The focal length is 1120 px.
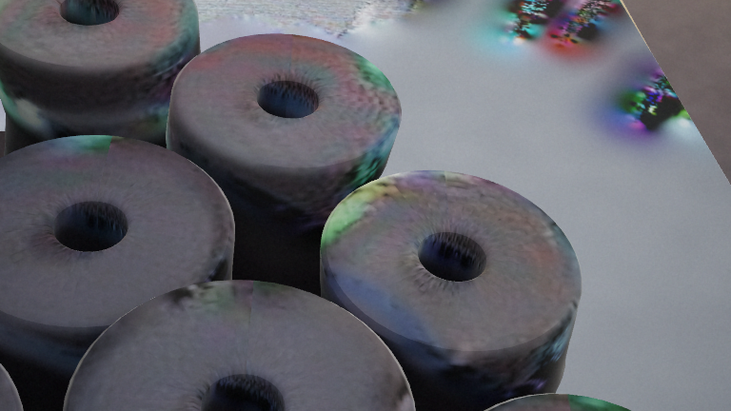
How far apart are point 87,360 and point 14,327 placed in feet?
0.059

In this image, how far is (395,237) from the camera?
0.250 meters

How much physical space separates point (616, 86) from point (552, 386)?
33.9 centimetres

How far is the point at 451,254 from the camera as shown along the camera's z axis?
0.851 ft

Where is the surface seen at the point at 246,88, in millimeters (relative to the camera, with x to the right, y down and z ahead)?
(-29, -29, 275)

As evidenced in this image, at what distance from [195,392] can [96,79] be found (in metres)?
0.102

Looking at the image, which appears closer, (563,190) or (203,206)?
(203,206)

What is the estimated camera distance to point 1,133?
0.461 meters

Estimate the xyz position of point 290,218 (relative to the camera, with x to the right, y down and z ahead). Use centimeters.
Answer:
(-1.8, 0.3, 26.4)

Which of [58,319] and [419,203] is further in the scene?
[419,203]

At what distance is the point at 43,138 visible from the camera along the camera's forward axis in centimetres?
28.8

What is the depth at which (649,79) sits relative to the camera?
57.4 cm

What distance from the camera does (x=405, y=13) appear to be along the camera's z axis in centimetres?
59.2

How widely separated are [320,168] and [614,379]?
204mm

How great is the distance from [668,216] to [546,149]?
0.064 meters

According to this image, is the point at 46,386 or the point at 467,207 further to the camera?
the point at 467,207

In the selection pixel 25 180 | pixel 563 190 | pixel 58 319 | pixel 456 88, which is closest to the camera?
pixel 58 319

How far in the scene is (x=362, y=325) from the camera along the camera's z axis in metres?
0.222

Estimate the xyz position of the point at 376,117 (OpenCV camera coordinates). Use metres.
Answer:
(0.003, -0.022, 0.273)

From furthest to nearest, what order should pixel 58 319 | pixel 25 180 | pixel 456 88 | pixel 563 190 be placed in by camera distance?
pixel 456 88, pixel 563 190, pixel 25 180, pixel 58 319

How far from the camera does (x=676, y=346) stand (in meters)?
0.434

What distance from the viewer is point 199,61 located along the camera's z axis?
281mm
